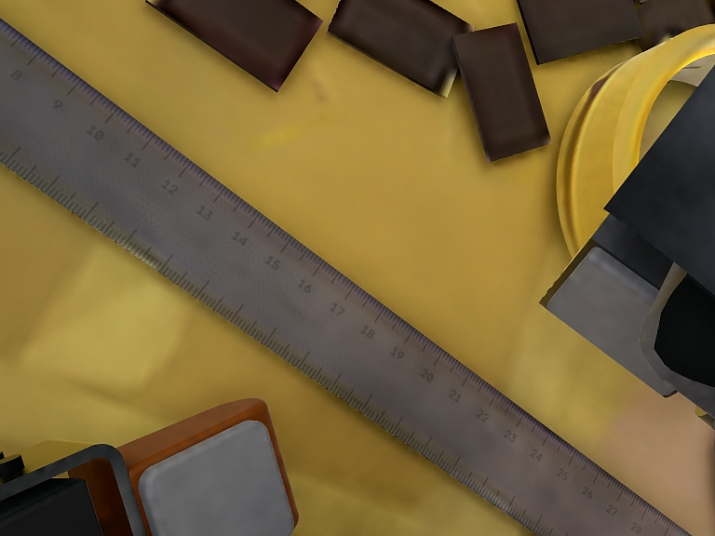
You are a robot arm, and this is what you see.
Q: Would you say the grey metal ruler at (351,361) or point (101,456) is farther from the camera?
A: grey metal ruler at (351,361)
Q: What's the z-distance of point (141,219) from the camera, in mm? Number only.
A: 166
Q: Which is at a greater distance from the camera, point (427,27) or point (135,490)?
A: point (427,27)
Q: Report the depth value at point (249,248). (in mm) Number only.
A: 173
Q: Checking: how far is point (249,248) from point (292,301), in mm? Number only.
A: 17
Q: What is the distance between the camera and point (123,244), in mm? Number only.
A: 164
